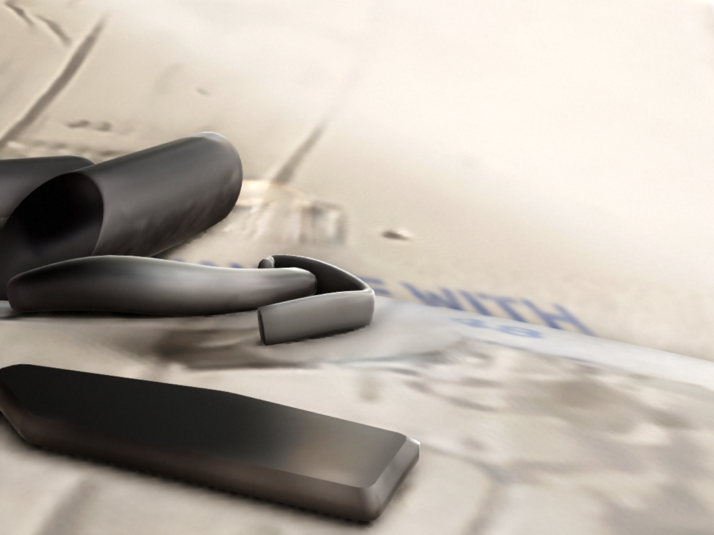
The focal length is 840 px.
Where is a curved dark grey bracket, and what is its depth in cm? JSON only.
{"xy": [295, 305], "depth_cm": 14.9}
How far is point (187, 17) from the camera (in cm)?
28.7
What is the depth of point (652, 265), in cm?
20.3
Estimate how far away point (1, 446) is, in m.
0.116
